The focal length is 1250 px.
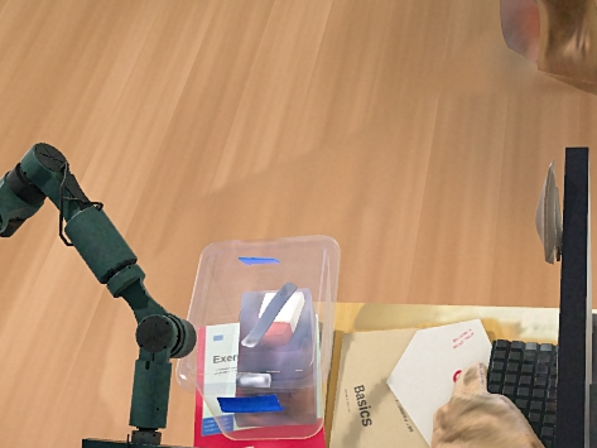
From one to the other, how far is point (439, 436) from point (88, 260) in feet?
1.736

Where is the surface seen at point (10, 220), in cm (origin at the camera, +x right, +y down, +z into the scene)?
(-39.2, -0.5, 170.8)

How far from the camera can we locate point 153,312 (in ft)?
5.328

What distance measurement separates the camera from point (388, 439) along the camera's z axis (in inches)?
68.87

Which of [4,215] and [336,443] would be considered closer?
[4,215]

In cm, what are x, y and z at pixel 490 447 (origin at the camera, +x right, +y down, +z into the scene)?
(25.0, 29.1, 164.2)

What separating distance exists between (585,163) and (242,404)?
1.801 feet

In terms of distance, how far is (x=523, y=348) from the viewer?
71.11 inches

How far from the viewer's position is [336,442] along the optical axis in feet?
5.776

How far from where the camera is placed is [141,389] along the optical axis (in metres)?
1.561

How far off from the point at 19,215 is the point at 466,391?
0.663 meters

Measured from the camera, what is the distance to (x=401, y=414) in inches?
69.96

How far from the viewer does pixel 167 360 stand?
1.581 m

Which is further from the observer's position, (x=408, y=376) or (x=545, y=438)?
(x=408, y=376)

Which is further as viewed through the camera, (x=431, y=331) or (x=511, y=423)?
(x=431, y=331)

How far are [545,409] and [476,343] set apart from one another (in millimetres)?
163

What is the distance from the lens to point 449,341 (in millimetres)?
1853
